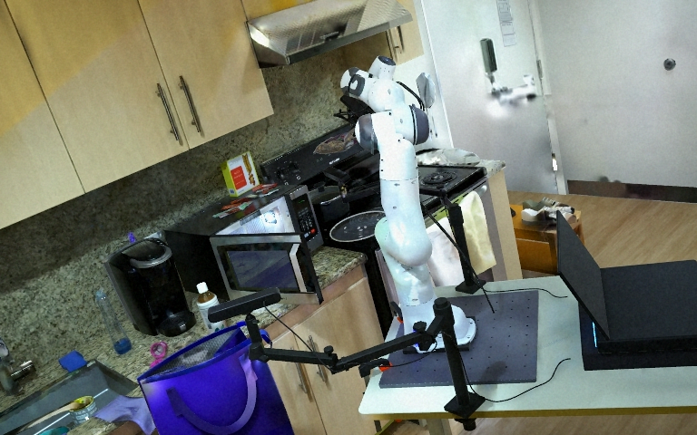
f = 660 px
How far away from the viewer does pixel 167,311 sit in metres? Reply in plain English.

Close to 2.40 meters.

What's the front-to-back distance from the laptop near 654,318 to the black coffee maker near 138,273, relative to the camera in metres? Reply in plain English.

0.57 meters behind.

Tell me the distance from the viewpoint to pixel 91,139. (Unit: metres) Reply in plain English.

Roughly 2.11 meters.

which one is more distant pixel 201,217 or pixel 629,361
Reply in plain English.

Pixel 201,217 is the more distant one.

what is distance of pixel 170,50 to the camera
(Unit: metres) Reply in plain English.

Around 2.26 meters.

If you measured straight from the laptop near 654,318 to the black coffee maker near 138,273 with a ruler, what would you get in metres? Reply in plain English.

Approximately 1.63 meters.

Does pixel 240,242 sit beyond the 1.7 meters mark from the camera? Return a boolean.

true

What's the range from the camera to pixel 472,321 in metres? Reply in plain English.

I'd estimate 2.05 meters.

